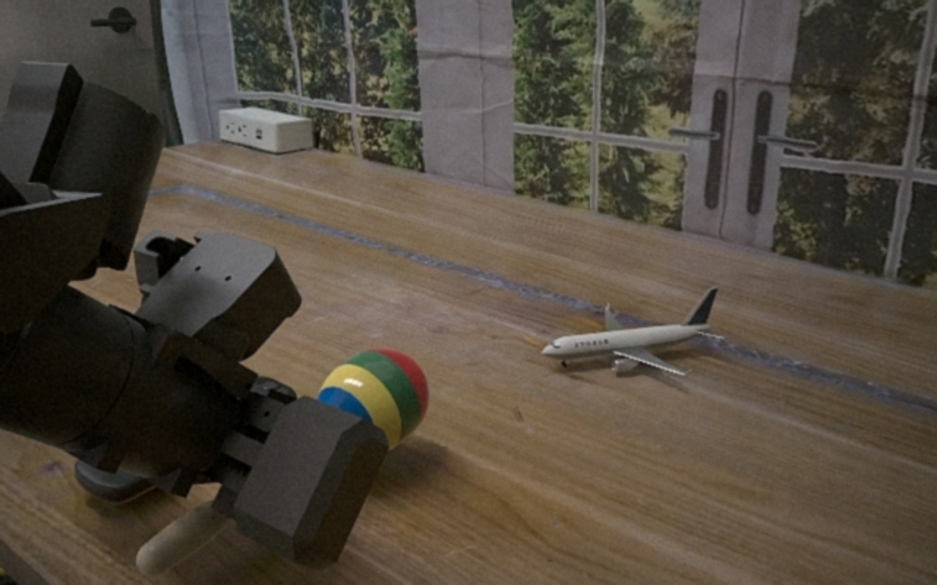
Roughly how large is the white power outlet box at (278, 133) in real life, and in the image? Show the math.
Real span ≈ 15.3 cm
Edge pixels: (219, 121), (312, 141)
Span in pixels = √((312 − 219)² + (141 − 121)²) = 95 px
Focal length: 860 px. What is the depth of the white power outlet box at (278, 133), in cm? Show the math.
Depth = focal length × real span ÷ span in pixels = 860 × 15.3 ÷ 95 = 138.5 cm
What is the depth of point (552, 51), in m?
1.010
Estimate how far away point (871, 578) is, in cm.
43.1
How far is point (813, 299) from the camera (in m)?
0.788
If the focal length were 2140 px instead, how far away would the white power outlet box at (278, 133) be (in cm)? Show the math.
Depth = focal length × real span ÷ span in pixels = 2140 × 15.3 ÷ 95 = 344.7 cm
